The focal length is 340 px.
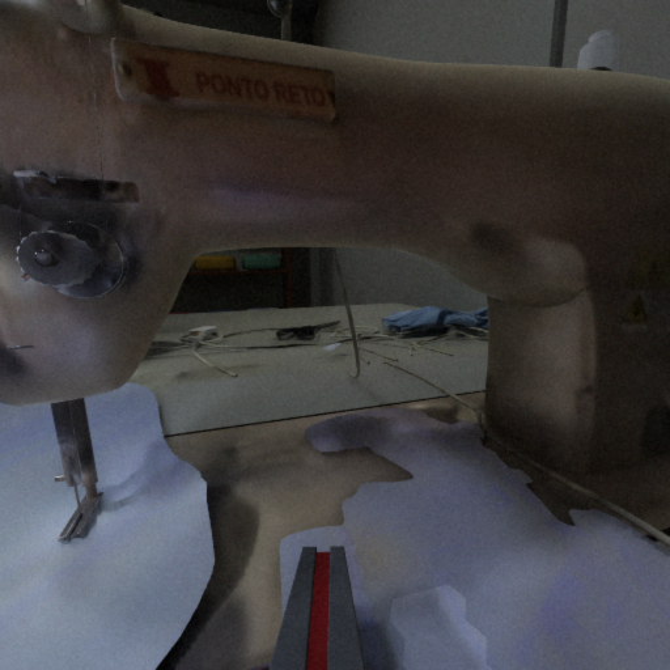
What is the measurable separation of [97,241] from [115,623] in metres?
0.129

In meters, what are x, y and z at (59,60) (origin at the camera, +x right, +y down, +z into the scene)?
(-0.090, -0.089, 0.109)

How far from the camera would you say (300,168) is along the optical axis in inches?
5.34

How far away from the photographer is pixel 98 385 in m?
0.148

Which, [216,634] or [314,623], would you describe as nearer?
[314,623]

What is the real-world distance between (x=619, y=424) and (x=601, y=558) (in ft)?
0.326

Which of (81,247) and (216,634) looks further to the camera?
(216,634)

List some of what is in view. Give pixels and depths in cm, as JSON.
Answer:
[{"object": "grey thread stand pole", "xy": [559, 38], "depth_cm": 50.0}, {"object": "black-handled scissors", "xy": [289, 334], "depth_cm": 62.9}]

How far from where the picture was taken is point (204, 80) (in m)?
0.115

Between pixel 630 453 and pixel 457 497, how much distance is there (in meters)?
0.129

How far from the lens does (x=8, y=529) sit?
164 mm

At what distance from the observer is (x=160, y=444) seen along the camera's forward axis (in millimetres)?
233

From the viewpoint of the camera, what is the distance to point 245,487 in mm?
200

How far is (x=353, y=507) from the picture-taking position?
175 millimetres

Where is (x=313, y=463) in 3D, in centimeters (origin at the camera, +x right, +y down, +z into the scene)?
(-1.4, 8.5, 22.2)

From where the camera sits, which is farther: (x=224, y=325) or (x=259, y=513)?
(x=224, y=325)

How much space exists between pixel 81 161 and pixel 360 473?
0.202m

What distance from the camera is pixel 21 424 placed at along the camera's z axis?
257 mm
